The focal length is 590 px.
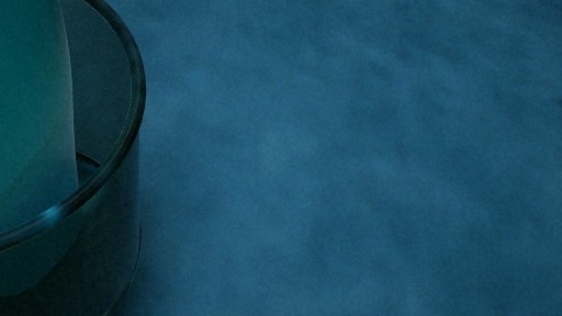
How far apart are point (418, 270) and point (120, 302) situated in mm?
114

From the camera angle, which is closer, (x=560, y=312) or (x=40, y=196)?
(x=40, y=196)

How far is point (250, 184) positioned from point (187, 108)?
4.6 centimetres

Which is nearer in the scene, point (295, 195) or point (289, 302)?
point (289, 302)

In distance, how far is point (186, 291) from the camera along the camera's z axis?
21.2 cm

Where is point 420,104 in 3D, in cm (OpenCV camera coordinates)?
(6.7, -2.5, 28.1)

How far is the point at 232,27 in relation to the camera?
28.5cm

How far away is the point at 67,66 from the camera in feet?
0.474

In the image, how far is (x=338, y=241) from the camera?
0.234 m

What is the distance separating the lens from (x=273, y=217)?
23.4 cm

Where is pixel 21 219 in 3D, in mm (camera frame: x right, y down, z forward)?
(-73, 17, 165)

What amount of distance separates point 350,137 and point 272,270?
74 millimetres

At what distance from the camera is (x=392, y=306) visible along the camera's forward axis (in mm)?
223

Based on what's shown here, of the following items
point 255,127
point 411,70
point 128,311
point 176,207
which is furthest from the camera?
point 411,70

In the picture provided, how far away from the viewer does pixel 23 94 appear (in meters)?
0.122

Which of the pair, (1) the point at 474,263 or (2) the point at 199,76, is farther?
(2) the point at 199,76

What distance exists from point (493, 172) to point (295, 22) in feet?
0.392

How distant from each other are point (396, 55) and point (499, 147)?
0.068m

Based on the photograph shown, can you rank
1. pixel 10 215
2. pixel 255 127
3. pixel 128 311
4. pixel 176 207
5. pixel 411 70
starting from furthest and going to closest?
pixel 411 70 → pixel 255 127 → pixel 176 207 → pixel 128 311 → pixel 10 215

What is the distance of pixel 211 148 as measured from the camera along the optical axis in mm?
246

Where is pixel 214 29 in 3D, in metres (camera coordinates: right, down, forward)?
(-0.032, -0.062, 0.283)

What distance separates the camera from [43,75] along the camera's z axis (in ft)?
0.418

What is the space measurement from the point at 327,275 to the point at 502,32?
0.592 ft
